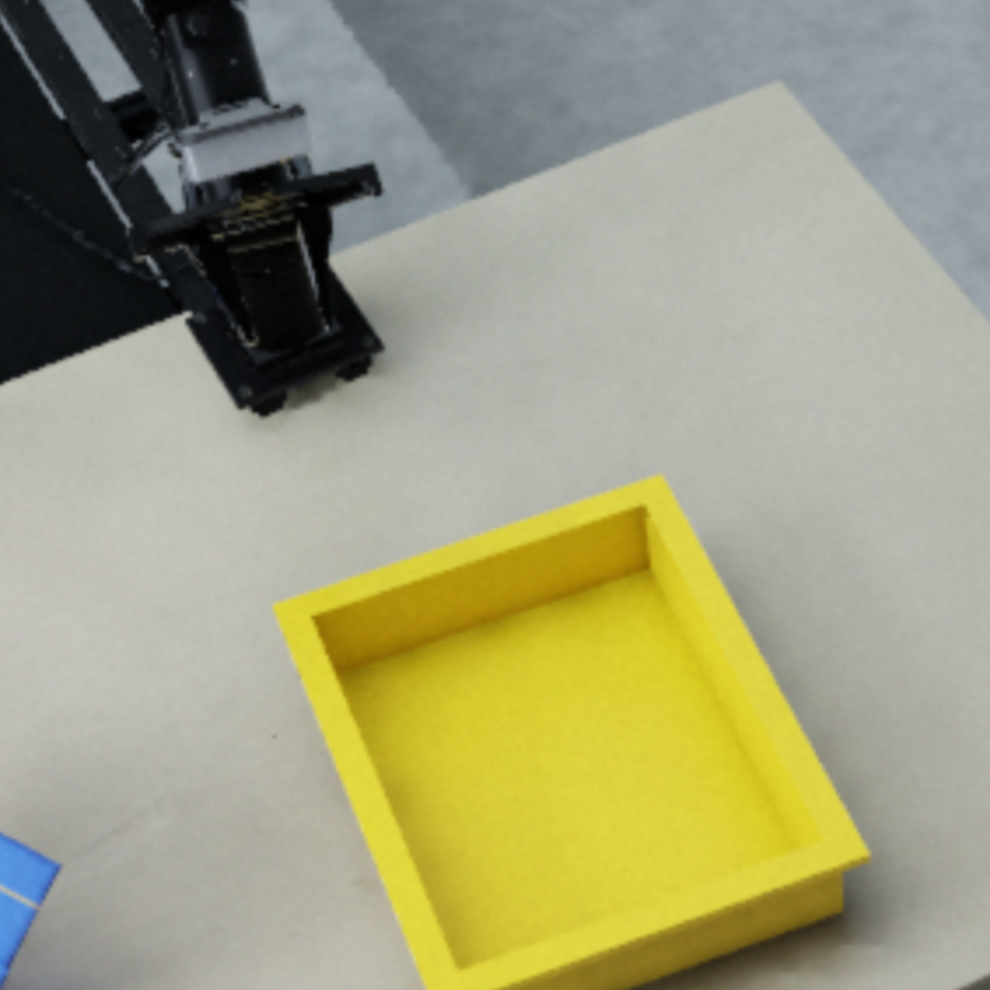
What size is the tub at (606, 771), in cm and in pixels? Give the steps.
True size ≈ 29.0 cm
Edge pixels: (364, 836), (768, 673)
Size in the image = sqrt((768 - 364)^2 + (836 - 673)^2) = 436 px
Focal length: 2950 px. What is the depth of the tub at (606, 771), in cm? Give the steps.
Depth = focal length * true size / size in the image = 2950 * 29.0 / 436 = 196.2 cm
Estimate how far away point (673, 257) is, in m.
2.34
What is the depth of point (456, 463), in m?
2.22
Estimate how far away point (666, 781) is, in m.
2.00
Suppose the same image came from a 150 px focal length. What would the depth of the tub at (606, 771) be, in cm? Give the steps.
Depth = focal length * true size / size in the image = 150 * 29.0 / 436 = 10.0 cm
